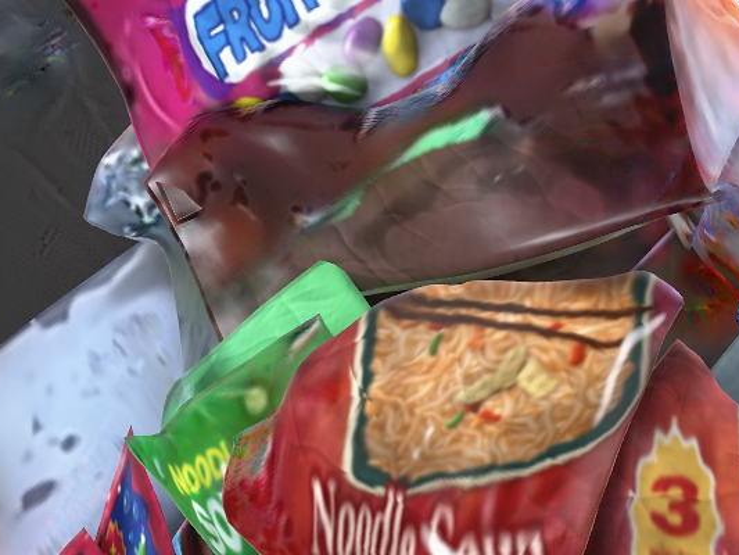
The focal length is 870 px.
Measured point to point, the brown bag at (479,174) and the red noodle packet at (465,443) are 147 mm apart.
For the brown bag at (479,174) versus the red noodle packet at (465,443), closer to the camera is the red noodle packet.
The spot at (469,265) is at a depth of 377 mm.
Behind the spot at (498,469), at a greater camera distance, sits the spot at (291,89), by 152 mm.
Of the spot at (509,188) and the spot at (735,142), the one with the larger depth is the spot at (509,188).
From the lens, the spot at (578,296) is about 284 mm away.
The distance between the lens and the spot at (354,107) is 406 mm.
